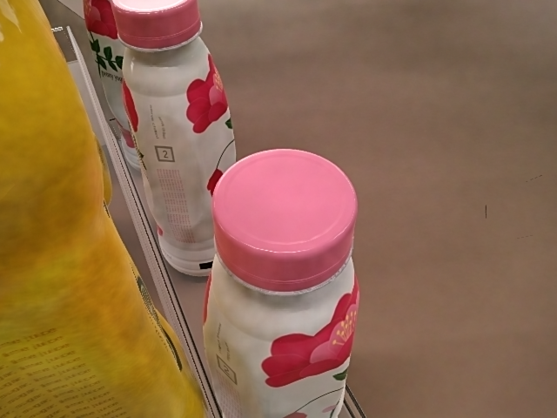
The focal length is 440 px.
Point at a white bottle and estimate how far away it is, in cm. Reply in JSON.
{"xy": [160, 103], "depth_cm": 22.0}
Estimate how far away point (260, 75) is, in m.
0.52
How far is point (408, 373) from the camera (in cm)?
28.6
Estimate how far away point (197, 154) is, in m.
0.24
